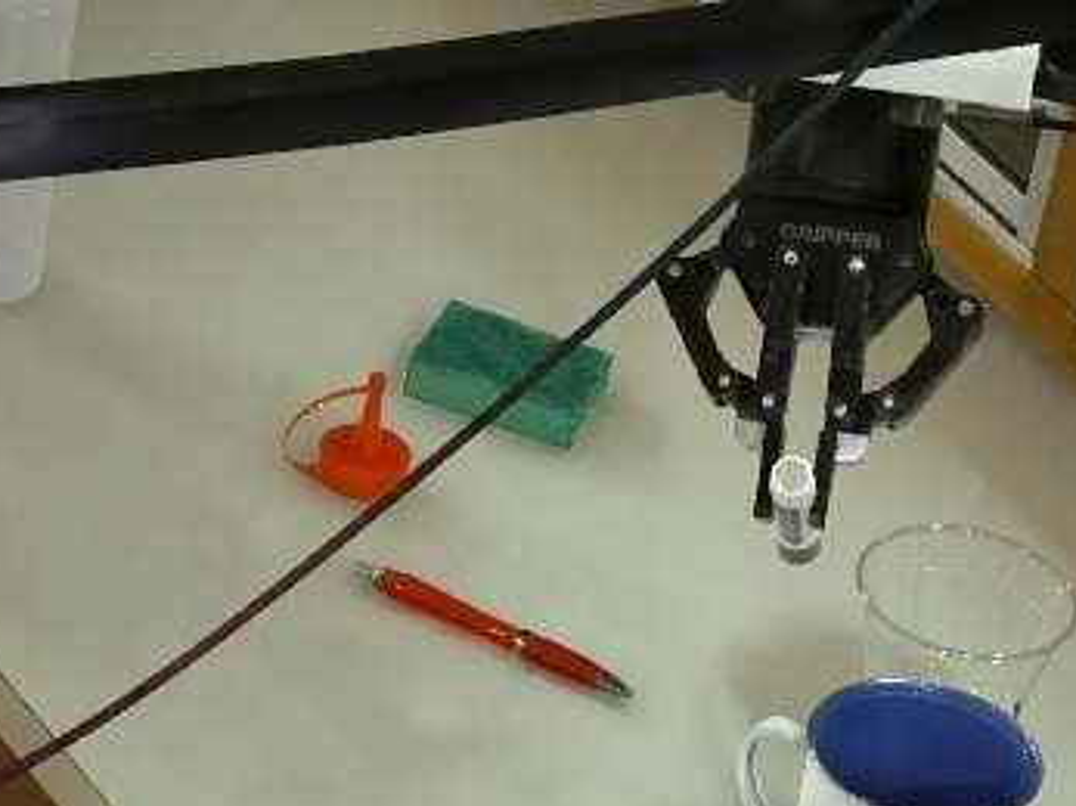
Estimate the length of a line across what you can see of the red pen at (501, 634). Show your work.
Real span ≈ 14.0 cm
Opposite edges: (350, 564), (631, 695)
Apparent span = sqrt((631 - 350)^2 + (695 - 564)^2) = 310 px
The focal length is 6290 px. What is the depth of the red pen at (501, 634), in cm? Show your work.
Depth = focal length * real span / apparent span = 6290 * 14.0 / 310 = 284.1 cm
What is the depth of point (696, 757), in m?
2.665
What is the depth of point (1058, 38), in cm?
200.2
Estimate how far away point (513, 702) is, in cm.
267.2
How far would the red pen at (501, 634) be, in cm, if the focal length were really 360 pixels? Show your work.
Depth = focal length * real span / apparent span = 360 * 14.0 / 310 = 16.3 cm
